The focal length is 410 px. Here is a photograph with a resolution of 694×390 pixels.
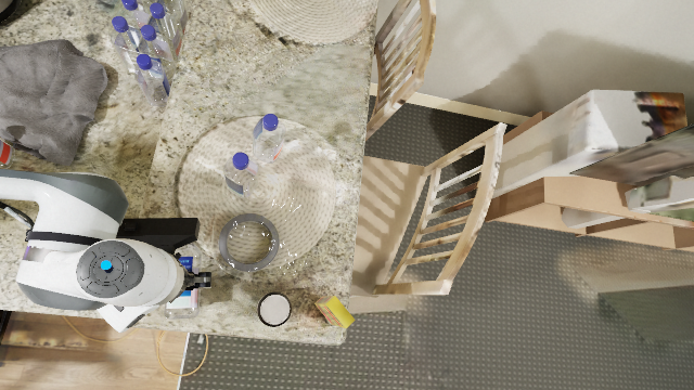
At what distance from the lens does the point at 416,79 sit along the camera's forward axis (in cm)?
97.9

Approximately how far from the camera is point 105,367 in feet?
5.32

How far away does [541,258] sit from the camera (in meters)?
2.18

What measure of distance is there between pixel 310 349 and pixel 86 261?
4.813 ft

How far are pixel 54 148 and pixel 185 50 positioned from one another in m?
0.38

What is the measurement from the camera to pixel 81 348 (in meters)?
1.62

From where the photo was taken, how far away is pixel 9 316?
4.996 feet

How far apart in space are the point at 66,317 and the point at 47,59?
1.11 metres

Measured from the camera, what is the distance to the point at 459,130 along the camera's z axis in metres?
2.26

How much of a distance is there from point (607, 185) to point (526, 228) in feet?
1.61

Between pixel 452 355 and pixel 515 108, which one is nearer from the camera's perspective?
pixel 452 355

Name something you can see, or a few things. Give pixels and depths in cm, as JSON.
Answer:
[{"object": "gray ring", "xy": [260, 248], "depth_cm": 88.1}, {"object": "seat", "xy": [377, 207], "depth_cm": 131.7}, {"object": "clear water bottle", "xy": [148, 83], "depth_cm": 94.5}, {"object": "gray towel", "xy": [31, 103], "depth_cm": 95.4}, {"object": "can", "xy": [274, 304], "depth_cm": 78.2}]

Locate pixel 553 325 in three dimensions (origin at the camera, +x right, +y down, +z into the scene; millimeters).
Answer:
(1063, 672, 2099)

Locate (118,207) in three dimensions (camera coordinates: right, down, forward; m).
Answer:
(-0.318, 0.017, 0.569)

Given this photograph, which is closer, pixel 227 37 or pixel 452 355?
pixel 227 37

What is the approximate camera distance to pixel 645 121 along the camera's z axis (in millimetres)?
1545

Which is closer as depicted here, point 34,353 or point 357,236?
point 357,236

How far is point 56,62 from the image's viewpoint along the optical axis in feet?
3.28
